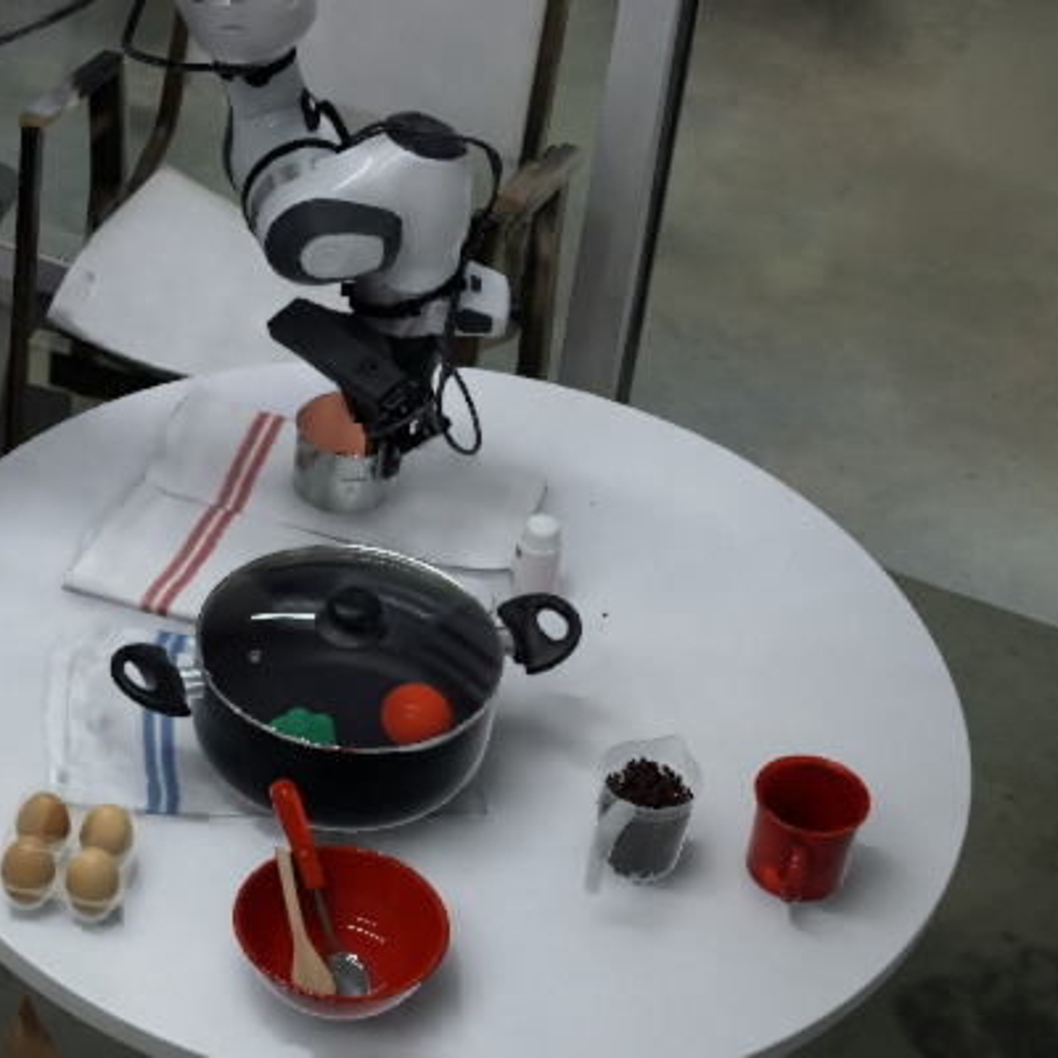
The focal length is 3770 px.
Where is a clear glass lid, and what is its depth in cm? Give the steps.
Position in the image: (419, 646)
Edge pixels: (196, 649), (502, 649)
Apparent size = 502 - 196 = 306 px
Actual size ≈ 24.2 cm
Distance from the camera = focal length * actual size / apparent size = 3770 * 24.2 / 306 = 298.2 cm
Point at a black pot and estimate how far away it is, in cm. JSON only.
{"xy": [329, 781], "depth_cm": 288.7}
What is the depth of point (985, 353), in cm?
477.5
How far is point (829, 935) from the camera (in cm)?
291.7
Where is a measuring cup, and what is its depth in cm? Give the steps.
Position in the image: (622, 839)
Edge pixels: (638, 880), (655, 738)
Apparent size = sqrt((655 - 638)^2 + (880 - 738)^2) = 143 px
Actual size ≈ 11.2 cm
Distance from the camera = focal length * actual size / apparent size = 3770 * 11.2 / 143 = 295.3 cm
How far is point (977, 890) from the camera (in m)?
4.00
